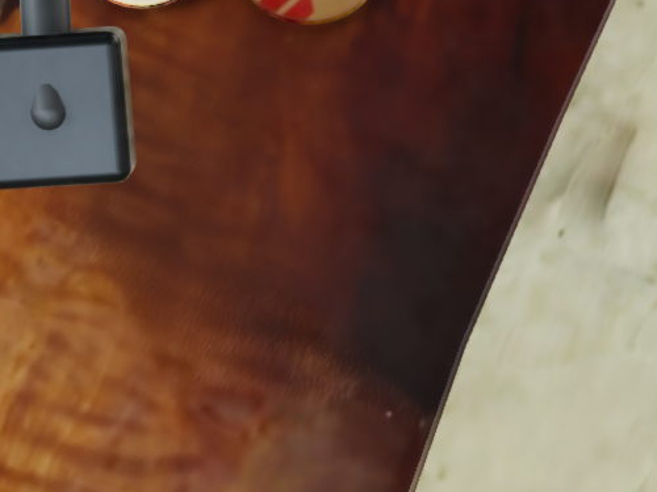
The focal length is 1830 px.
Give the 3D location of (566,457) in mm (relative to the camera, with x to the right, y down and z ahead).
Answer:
(183, 163, 1412)

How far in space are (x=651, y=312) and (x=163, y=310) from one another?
0.924 m

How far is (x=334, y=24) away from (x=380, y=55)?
0.86 inches

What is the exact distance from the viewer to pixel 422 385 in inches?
23.63

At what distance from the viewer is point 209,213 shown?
631mm

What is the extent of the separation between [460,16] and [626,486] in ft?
2.597

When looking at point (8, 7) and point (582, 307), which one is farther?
point (582, 307)

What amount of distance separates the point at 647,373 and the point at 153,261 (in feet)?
2.928

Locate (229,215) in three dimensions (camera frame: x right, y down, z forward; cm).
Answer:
(-3.4, -1.0, 63.1)

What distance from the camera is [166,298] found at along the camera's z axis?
613 mm

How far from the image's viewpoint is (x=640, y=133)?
156.9 centimetres

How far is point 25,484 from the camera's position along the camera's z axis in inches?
22.72

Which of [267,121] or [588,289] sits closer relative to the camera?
[267,121]

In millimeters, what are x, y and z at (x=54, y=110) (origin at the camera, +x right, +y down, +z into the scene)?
(-74, -37, 493)

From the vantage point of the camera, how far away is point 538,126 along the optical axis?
654mm

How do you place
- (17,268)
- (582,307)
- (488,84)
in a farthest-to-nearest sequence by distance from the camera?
(582,307), (488,84), (17,268)

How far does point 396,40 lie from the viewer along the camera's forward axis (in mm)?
672

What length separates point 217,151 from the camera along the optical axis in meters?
0.644

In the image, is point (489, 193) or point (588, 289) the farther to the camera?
point (588, 289)

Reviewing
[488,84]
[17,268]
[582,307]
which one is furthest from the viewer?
[582,307]

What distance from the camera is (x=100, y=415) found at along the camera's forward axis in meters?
0.590

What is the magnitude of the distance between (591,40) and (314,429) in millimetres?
189

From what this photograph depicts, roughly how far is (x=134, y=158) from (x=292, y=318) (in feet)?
0.390
